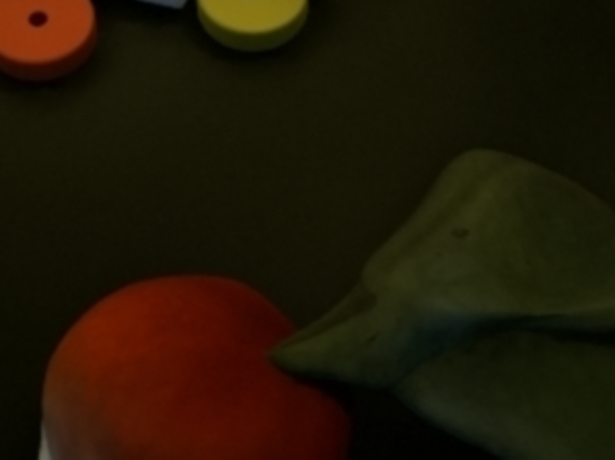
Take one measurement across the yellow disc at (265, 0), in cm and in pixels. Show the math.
Physical size ≈ 3.6 cm
Edges: (197, 0), (308, 0)
Apparent size = 308 - 197 = 111 px
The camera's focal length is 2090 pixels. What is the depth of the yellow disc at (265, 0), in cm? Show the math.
Depth = focal length · physical size / apparent size = 2090 · 3.6 / 111 = 67.8 cm
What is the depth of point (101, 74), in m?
0.68
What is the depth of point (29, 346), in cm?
61.9
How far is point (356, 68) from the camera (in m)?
0.67
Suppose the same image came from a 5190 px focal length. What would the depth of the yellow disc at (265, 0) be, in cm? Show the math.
Depth = focal length · physical size / apparent size = 5190 · 3.6 / 111 = 168.3 cm
